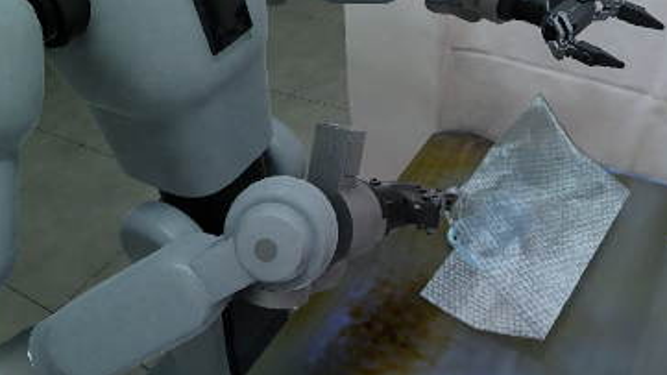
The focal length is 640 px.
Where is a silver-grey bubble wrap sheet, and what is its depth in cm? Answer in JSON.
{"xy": [507, 217], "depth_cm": 81.7}
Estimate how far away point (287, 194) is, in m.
0.499
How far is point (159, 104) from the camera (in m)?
0.667
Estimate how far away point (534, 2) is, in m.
0.825
